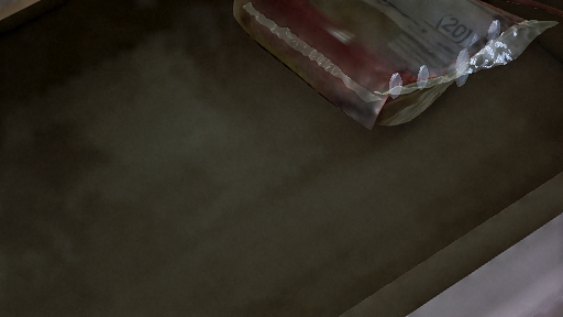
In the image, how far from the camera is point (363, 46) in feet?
0.936

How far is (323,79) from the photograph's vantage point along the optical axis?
0.302m

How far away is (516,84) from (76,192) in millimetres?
338

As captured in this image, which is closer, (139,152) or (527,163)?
(527,163)

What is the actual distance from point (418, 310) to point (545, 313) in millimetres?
24

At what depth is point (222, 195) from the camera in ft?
1.113

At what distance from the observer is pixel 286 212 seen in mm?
327

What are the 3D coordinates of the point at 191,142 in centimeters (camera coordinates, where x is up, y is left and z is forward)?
(1.2, 6.9, 36.3)

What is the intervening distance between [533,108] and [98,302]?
331 mm

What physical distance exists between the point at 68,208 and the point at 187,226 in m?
0.095

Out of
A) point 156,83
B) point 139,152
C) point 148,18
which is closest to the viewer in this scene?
point 139,152

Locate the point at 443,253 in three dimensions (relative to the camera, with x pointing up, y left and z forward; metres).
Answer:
(-0.027, -0.045, 0.132)

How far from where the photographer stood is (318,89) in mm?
308

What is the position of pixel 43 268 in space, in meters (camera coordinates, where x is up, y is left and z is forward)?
(-0.077, 0.168, 0.333)

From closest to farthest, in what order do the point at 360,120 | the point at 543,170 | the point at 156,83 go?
the point at 360,120
the point at 543,170
the point at 156,83

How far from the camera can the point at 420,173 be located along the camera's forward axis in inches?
12.85

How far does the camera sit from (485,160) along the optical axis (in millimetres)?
324

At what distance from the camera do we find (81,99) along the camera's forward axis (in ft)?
1.301

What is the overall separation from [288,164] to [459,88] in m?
0.140

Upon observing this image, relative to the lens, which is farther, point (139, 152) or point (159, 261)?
point (139, 152)

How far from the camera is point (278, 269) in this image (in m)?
0.310

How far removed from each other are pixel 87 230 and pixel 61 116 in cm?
10.9

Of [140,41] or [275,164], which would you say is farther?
[140,41]
